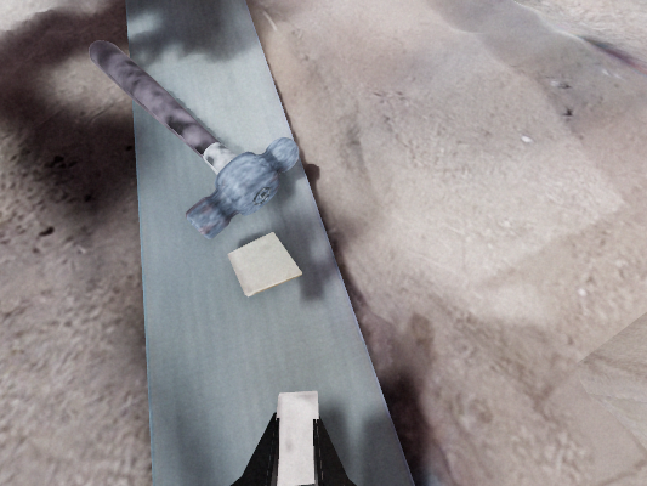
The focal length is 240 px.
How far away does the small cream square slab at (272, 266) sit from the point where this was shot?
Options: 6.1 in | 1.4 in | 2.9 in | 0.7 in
6.1 in
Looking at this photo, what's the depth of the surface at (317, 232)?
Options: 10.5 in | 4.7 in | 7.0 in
7.0 in
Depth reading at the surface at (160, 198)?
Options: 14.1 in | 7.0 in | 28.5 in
7.0 in
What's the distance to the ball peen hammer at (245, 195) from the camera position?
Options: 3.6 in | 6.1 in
6.1 in
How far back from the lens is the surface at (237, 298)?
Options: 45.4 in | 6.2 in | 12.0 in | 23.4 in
6.2 in
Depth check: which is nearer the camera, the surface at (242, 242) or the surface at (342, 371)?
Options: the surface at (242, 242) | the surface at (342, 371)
the surface at (342, 371)
